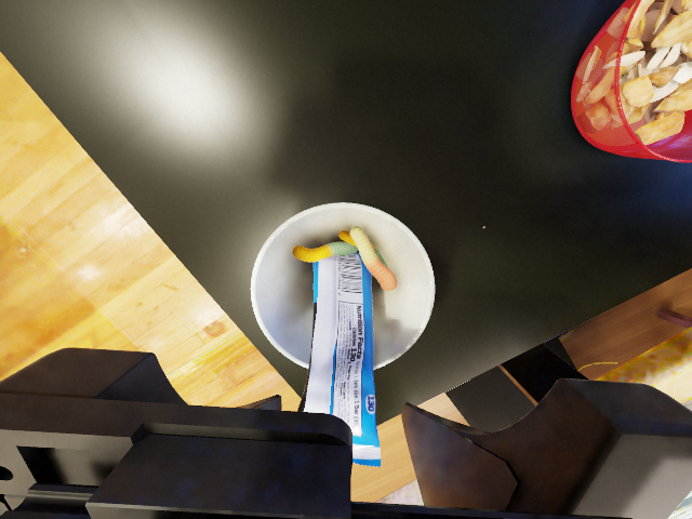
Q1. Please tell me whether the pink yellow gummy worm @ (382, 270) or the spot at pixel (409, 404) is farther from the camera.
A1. the pink yellow gummy worm @ (382, 270)

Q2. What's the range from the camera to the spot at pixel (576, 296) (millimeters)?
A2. 219 mm

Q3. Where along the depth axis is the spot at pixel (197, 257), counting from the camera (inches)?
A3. 8.1 in

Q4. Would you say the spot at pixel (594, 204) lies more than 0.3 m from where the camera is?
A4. no

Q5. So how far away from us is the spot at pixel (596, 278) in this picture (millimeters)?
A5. 215 mm

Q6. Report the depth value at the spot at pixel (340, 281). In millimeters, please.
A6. 170 mm

